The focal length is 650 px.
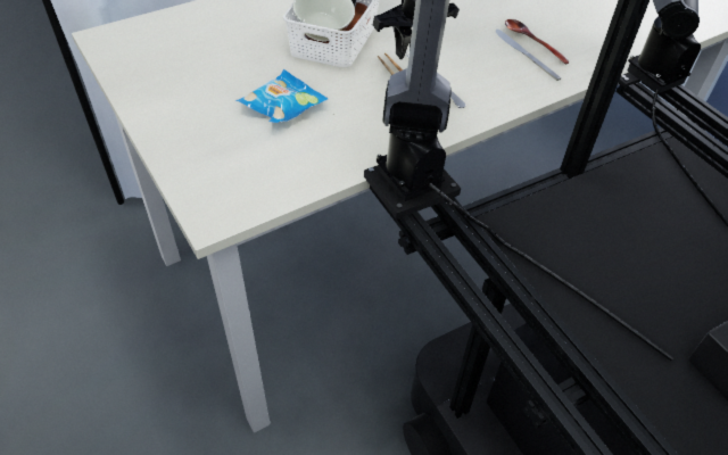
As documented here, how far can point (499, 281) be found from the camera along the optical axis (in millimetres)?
985

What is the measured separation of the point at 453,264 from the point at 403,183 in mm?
153

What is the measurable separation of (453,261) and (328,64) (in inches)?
21.82

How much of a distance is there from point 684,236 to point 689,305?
144 mm

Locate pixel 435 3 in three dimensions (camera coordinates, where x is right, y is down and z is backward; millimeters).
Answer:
(86, -272, -785)

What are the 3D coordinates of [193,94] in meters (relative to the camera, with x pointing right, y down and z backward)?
(-0.329, -0.256, -1.248)

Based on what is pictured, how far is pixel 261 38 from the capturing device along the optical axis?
1.39 meters

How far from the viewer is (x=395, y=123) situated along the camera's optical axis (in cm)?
96.7

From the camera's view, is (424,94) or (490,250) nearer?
(424,94)

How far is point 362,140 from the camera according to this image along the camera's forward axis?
3.849 feet

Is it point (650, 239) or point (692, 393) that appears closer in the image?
point (692, 393)

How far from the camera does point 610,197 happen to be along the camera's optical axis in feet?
3.67

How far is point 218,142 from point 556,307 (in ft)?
2.10

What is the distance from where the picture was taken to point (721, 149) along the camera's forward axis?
117.9 cm

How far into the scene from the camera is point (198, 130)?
118.0 centimetres

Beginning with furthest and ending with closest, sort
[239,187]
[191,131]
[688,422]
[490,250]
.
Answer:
[191,131], [239,187], [490,250], [688,422]

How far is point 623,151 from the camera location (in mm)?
1209

